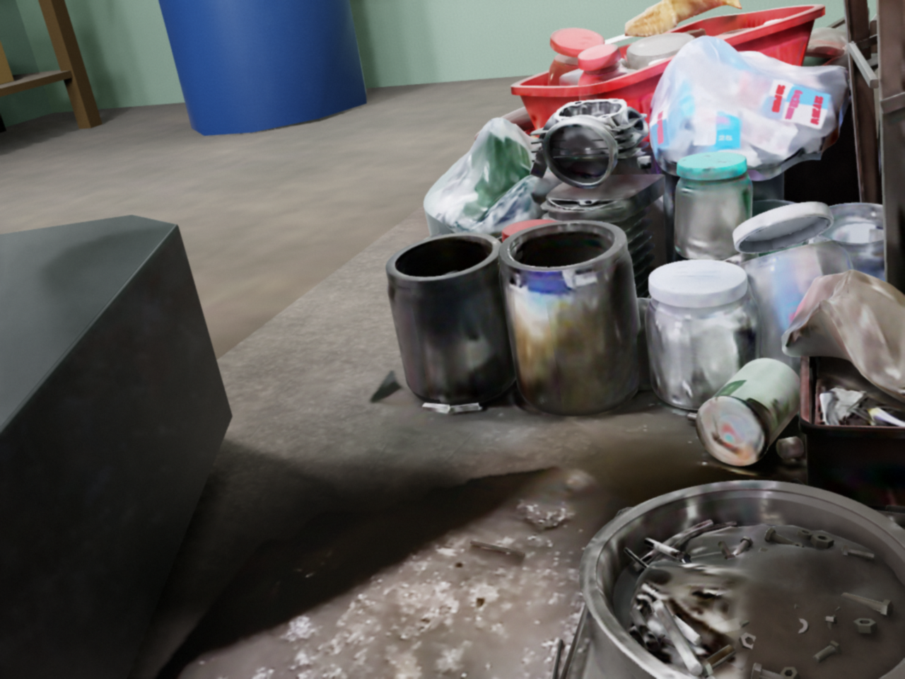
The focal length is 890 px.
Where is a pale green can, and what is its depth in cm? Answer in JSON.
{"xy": [744, 414], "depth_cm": 75.4}
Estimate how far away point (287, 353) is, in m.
1.146
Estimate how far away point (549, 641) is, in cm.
62.9
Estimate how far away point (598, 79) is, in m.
1.085
